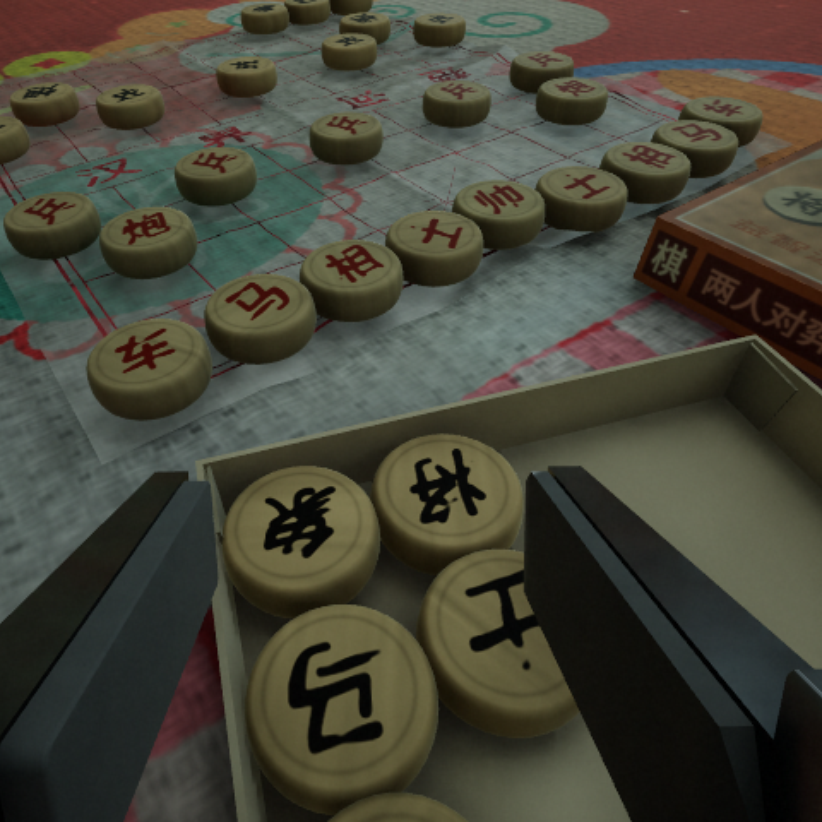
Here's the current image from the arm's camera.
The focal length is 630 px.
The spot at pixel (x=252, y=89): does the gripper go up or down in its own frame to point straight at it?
up
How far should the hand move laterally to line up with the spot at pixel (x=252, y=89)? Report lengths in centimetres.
5.0cm left
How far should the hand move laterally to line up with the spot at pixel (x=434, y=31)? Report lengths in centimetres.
4.0cm right
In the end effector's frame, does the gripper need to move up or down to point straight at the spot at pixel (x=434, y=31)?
up
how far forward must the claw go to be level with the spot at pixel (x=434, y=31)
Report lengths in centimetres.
30.4cm
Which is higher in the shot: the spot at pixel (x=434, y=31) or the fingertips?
the spot at pixel (x=434, y=31)
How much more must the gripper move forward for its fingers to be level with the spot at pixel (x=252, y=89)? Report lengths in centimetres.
25.0cm
